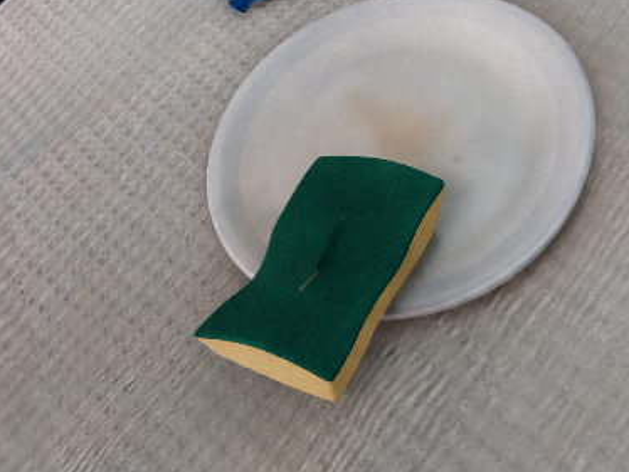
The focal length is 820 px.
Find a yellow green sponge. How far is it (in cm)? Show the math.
Pixel: (318, 279)
Edge pixels: (261, 374), (384, 159)
Span in the image = sqrt((384 - 261)^2 + (374 - 159)^2) = 248 px
Real span: about 9.9 cm
Distance from the camera = focal length * real span / span in the image = 820 * 9.9 / 248 = 32.7 cm
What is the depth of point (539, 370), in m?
0.315
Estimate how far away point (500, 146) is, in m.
0.364
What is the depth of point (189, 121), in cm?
42.0
